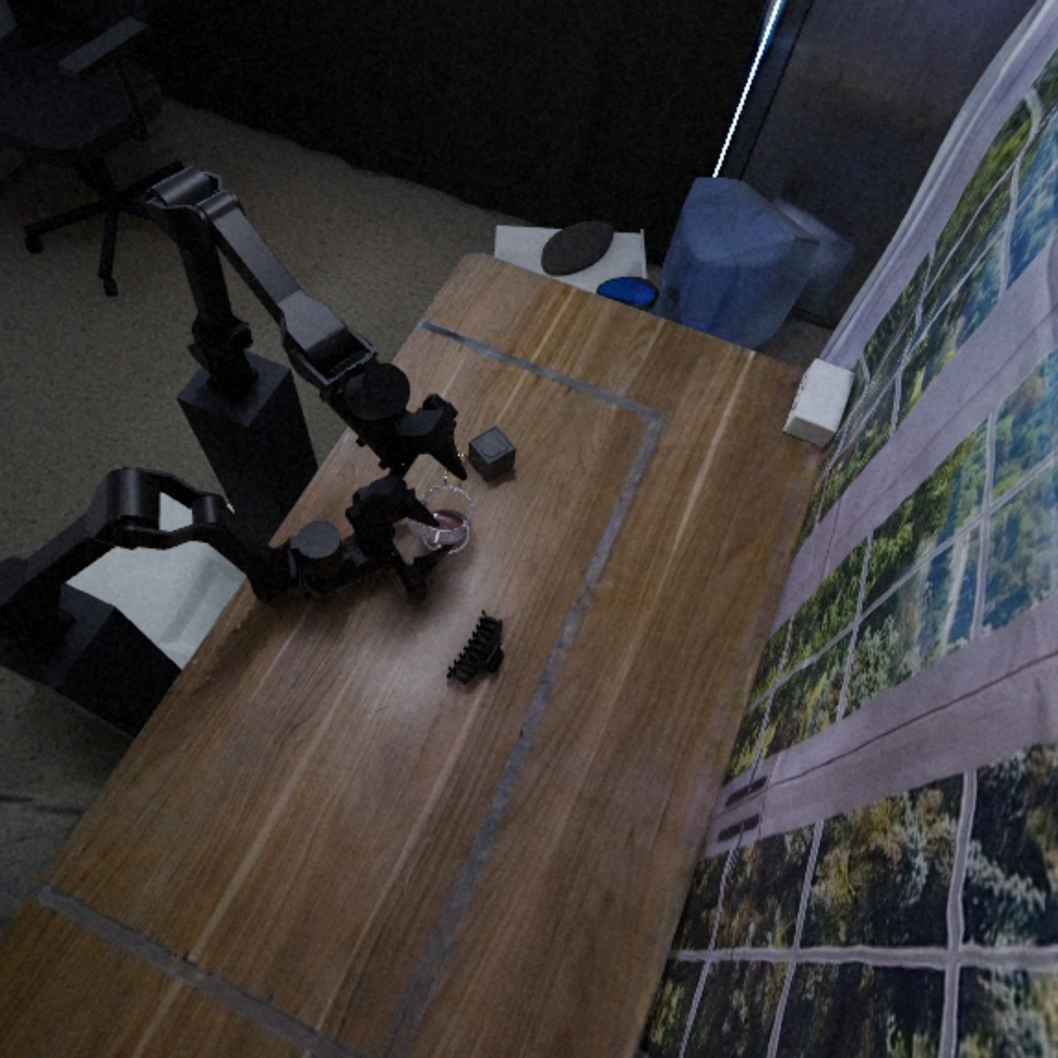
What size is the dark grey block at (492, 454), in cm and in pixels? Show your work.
Physical size ≈ 7.2 cm
Edges: (476, 435), (505, 470)
Size in pixels = √((505 - 476)² + (470 - 435)²) = 45 px
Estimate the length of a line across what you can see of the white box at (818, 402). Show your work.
Physical size ≈ 7.7 cm
Edges: (798, 395), (843, 412)
Size in pixels = √((843 - 798)² + (412 - 395)²) = 48 px
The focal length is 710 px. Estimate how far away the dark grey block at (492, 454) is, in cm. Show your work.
Distance = focal length × physical size / size in pixels = 710 × 7.2 / 45 = 113.6 cm
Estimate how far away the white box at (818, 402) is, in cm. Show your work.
Distance = focal length × physical size / size in pixels = 710 × 7.7 / 48 = 113.9 cm
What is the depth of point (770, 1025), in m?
0.58
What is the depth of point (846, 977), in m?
0.52
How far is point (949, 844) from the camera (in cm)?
46.0
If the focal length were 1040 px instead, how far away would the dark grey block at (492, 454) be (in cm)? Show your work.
Distance = focal length × physical size / size in pixels = 1040 × 7.2 / 45 = 166.4 cm
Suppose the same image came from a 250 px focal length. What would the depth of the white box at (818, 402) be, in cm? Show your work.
Distance = focal length × physical size / size in pixels = 250 × 7.7 / 48 = 40.1 cm
